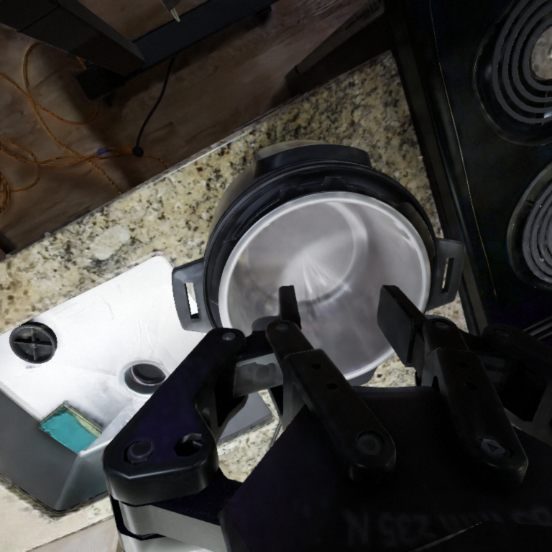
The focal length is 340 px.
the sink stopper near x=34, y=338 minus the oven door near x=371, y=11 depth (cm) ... 24
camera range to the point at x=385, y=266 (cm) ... 40
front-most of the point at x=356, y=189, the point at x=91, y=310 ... point at x=356, y=189
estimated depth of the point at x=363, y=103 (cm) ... 45
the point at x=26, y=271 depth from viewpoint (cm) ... 48
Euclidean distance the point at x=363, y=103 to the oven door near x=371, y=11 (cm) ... 11
